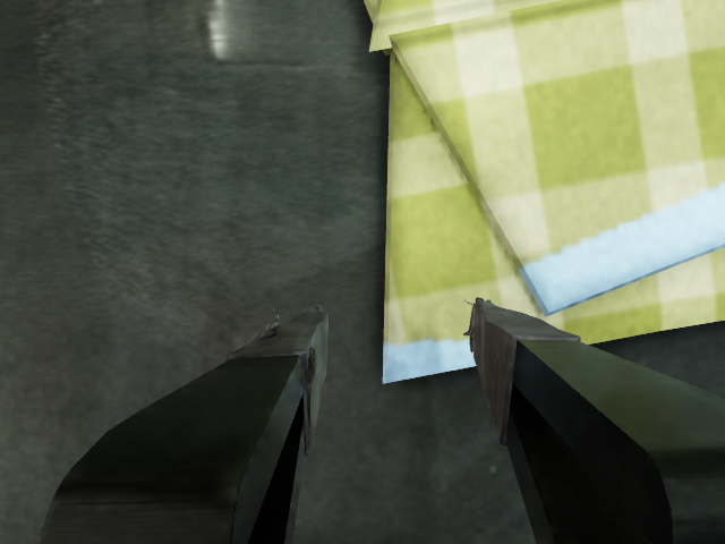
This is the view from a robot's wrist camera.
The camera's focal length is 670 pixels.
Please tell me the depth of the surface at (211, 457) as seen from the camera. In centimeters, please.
7.8 centimetres
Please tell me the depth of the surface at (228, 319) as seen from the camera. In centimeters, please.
18.6 centimetres
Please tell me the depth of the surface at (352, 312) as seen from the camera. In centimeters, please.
18.4 centimetres
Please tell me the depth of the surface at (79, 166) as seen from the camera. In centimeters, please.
18.4 centimetres
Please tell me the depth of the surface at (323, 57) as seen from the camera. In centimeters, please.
17.8 centimetres
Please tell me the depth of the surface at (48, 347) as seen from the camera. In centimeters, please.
18.9 centimetres
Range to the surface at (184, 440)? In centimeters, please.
8.2 centimetres
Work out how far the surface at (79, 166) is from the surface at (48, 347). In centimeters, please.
5.2 centimetres
